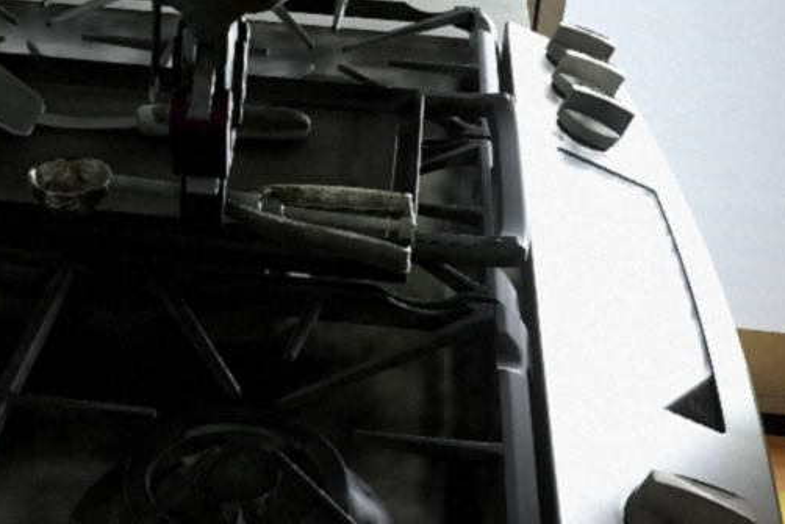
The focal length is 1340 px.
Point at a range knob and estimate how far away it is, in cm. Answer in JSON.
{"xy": [612, 118], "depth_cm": 102.5}
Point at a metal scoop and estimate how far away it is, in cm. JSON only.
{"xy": [243, 207], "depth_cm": 68.5}
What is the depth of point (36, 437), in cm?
75.7
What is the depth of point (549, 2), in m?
1.944
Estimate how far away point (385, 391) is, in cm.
81.3
